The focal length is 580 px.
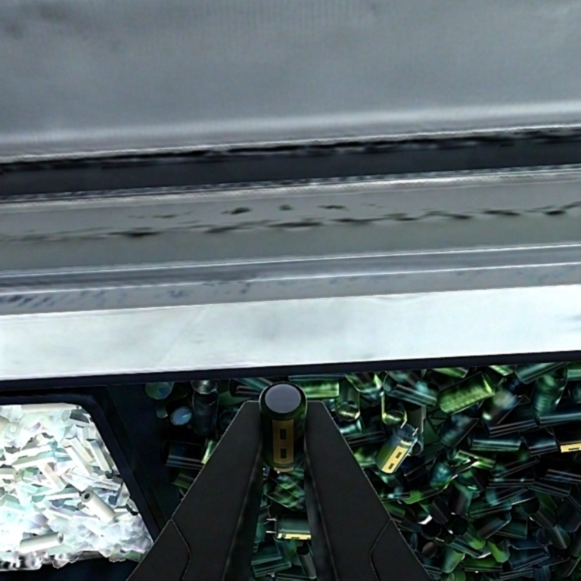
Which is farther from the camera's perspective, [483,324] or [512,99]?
[512,99]

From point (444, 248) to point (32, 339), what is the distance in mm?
94

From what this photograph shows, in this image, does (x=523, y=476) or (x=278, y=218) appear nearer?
(x=278, y=218)

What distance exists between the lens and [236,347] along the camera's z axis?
135mm

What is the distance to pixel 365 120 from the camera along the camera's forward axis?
16.4 cm

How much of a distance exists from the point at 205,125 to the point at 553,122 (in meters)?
0.099

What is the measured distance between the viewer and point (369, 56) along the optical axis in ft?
0.497

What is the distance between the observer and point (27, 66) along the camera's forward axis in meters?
0.151

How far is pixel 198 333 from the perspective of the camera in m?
0.131

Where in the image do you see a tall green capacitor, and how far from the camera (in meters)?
(284,407), 0.114 meters

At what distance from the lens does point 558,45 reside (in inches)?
5.95

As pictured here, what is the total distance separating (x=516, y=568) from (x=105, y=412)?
0.255m

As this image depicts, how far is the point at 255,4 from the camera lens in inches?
5.59

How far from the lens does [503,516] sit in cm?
27.5

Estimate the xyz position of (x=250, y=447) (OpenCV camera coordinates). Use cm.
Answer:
(-0.7, 2.9, 10.9)

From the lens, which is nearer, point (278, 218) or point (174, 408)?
point (278, 218)

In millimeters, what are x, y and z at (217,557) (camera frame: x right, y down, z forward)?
(-11, 39, 85)

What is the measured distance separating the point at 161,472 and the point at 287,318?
0.126m
